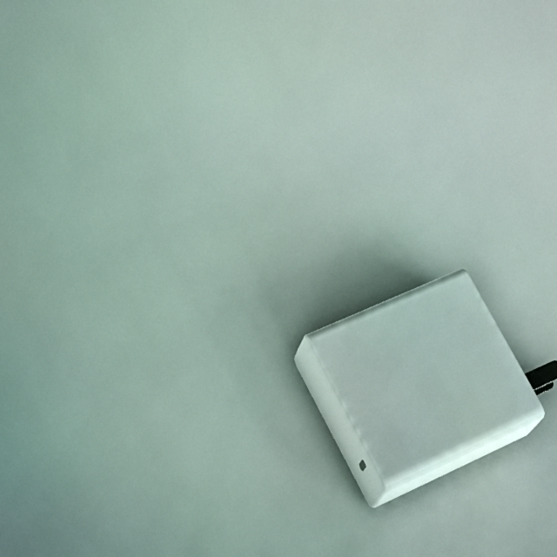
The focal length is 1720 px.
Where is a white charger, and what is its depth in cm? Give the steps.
Pixel: (392, 419)
Edge pixels: (328, 427), (506, 342)
Size in the image = √((506 − 328)² + (427 − 342)²) = 197 px
True size ≈ 6.6 cm
Distance from the camera = focal length × true size ÷ size in the image = 1720 × 6.6 ÷ 197 = 57.6 cm
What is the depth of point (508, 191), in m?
0.629
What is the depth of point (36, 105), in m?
0.600
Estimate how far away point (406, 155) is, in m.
0.625
